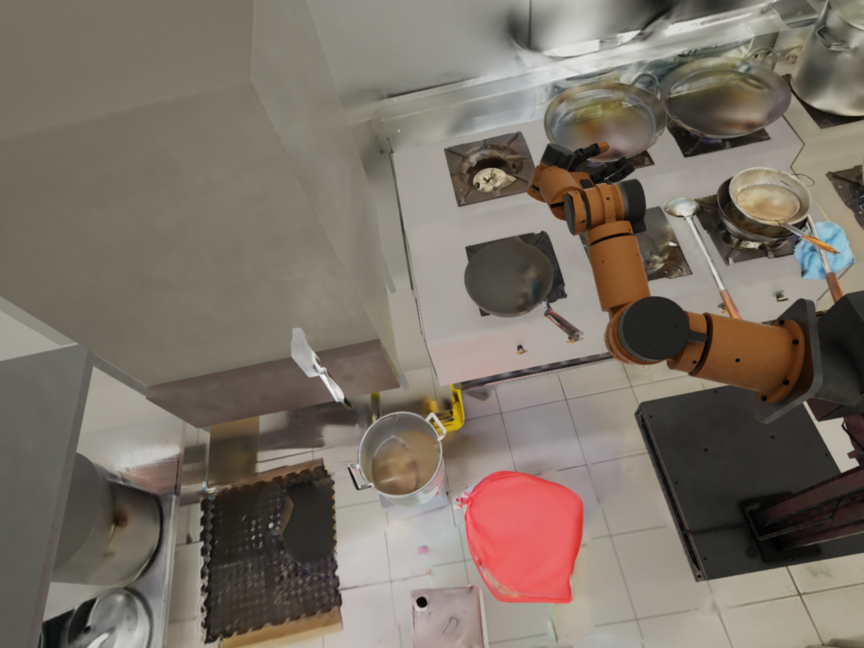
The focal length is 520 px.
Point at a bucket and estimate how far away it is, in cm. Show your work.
Location: (511, 553)
Endpoints: (466, 535), (581, 537)
Apparent span = √((581 - 466)² + (537 - 535)²) = 115 px
Physical span ≈ 38.2 cm
Depth = focal length · physical span / apparent span = 520 · 38.2 / 115 = 172.7 cm
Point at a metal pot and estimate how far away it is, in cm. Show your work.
Location: (414, 471)
Endpoints: (395, 504), (398, 411)
Apparent span = √((398 - 395)² + (504 - 411)²) = 93 px
Physical span ≈ 32.5 cm
Depth = focal length · physical span / apparent span = 520 · 32.5 / 93 = 181.7 cm
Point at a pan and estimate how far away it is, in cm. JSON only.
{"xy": [501, 286], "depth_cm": 176.8}
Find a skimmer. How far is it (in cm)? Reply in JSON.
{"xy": [754, 200], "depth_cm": 173.7}
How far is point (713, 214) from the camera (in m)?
1.814
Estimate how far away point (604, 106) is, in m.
1.867
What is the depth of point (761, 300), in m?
1.801
